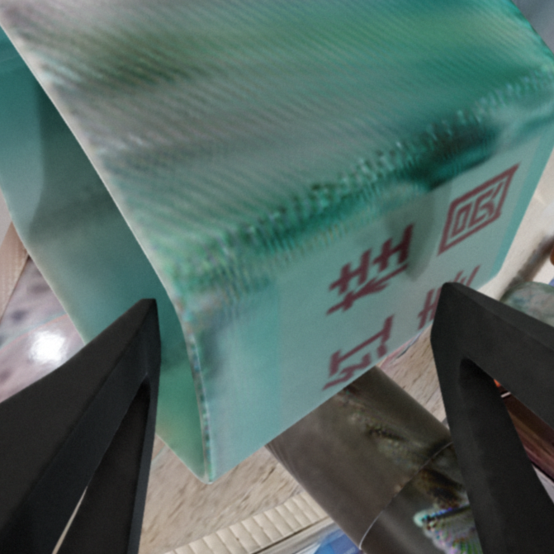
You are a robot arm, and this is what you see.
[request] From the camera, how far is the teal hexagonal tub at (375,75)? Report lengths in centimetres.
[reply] 9.6 cm
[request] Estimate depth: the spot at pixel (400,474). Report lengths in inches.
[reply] 10.7 in
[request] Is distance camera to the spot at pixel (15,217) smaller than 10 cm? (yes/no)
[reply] No
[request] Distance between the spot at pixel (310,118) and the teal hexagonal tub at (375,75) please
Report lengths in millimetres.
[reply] 16 mm
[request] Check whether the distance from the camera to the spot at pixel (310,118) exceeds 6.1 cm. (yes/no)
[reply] Yes
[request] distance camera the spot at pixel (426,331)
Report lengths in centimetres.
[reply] 48.4 cm
